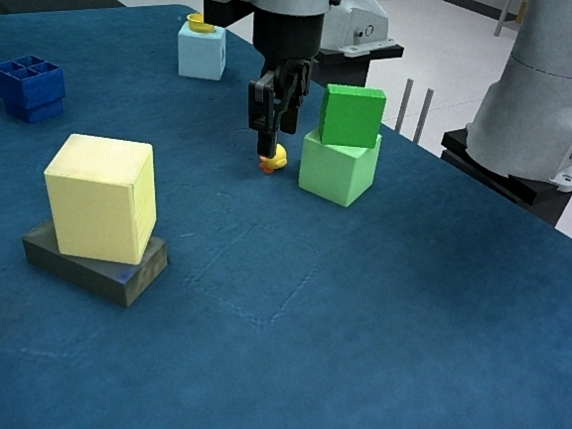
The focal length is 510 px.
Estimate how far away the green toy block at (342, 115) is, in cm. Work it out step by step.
Real size ≈ 6.9 cm
Edge pixels: (319, 113), (381, 119)
Apparent size = √((381 - 319)² + (119 - 113)²) = 62 px
Distance from the camera = focal length · real size / apparent size = 510 · 6.9 / 62 = 56.8 cm
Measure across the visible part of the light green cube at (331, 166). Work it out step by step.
Real size ≈ 9.5 cm
Edge pixels: (300, 162), (374, 172)
Apparent size = √((374 - 300)² + (172 - 162)²) = 75 px
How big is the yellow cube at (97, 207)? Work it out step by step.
Real size ≈ 10.4 cm
Edge pixels: (91, 258), (107, 138)
Apparent size = √((107 - 91)² + (258 - 138)²) = 121 px
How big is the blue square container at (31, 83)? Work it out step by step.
Real size ≈ 9.3 cm
Edge pixels: (22, 57), (40, 121)
Apparent size = √((40 - 22)² + (121 - 57)²) = 66 px
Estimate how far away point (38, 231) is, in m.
0.455
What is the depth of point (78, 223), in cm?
41.3
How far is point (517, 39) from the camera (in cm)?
63.9
